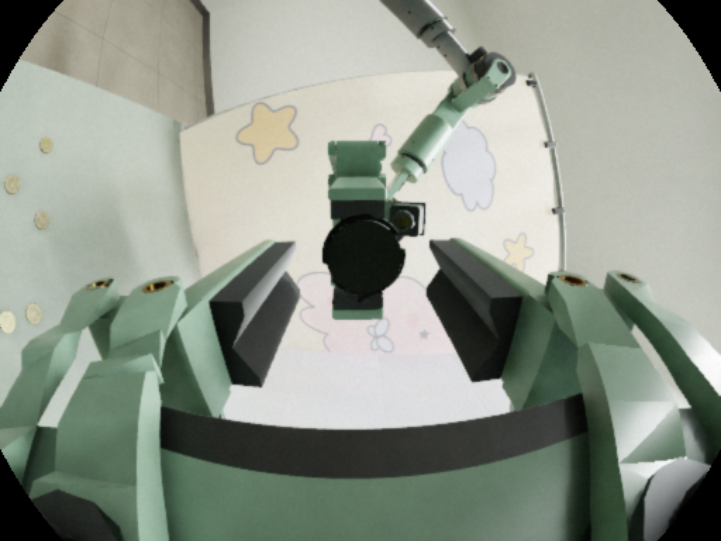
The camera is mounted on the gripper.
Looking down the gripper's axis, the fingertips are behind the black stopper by 1.1 centimetres.
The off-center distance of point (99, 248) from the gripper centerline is 35.8 centimetres to the left.
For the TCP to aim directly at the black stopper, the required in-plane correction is 0.0 centimetres to the right and 0.6 centimetres up.
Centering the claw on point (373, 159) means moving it 0.7 centimetres to the right and 4.2 centimetres up.
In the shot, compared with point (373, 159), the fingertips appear lower.
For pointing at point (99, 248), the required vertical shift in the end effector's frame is down.
